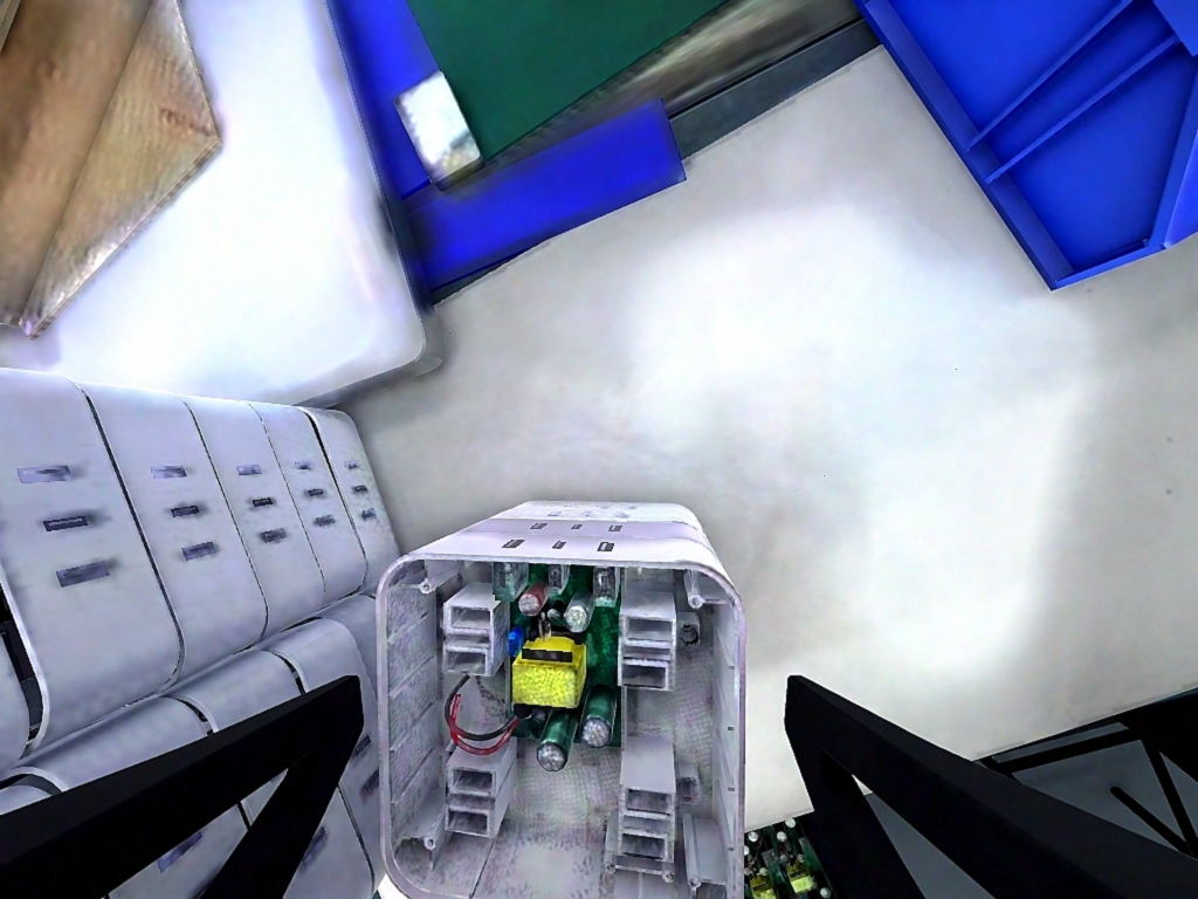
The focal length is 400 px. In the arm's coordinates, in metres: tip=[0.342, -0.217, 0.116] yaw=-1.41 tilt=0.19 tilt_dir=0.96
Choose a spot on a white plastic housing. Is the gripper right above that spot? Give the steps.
White plastic housing: at (199, 567)
Going straight down, the gripper lands at: (588, 651)
Offset right in the image ≈ -0.116 m
Offset up in the image ≈ 0.023 m
Image right, in the arm's axes = (cos(yaw), sin(yaw)) = (cos(-1.41), sin(-1.41)) = (0.160, -0.987)
Image up, in the arm's axes = (-sin(yaw), cos(yaw)) = (0.987, 0.160)
Move = offset right * image right + offset up * image up = -0.116 * (0.160, -0.987) + 0.023 * (0.987, 0.160) = (0.004, 0.118) m
Target = tip + move = (0.342, -0.217) + (0.004, 0.118) = (0.346, -0.099) m
Distance to move = sqrt(0.004^2 + 0.118^2) = 0.118 m
Lined up (within 0.02 m)? 0.118 >= 0.02, so no
